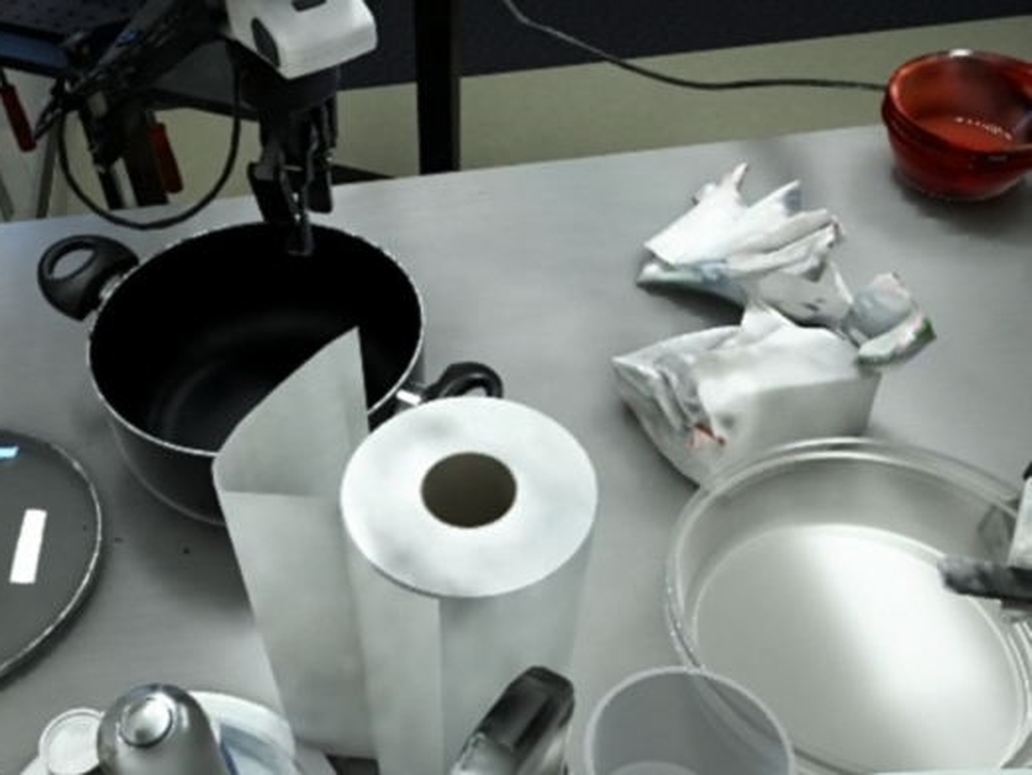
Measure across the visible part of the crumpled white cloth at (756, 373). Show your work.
Physical span ≈ 21.6 cm
Opposite edges: (630, 415), (927, 317)
Apparent span = √((927 - 630)² + (415 - 317)²) = 313 px
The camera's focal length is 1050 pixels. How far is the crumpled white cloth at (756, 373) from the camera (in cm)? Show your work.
Depth = focal length · physical span / apparent span = 1050 · 21.6 / 313 = 72.5 cm
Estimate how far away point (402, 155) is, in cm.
263.1
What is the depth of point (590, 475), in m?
0.448
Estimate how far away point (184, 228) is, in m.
1.011
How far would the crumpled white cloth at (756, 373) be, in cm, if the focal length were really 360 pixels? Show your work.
Depth = focal length · physical span / apparent span = 360 · 21.6 / 313 = 24.8 cm
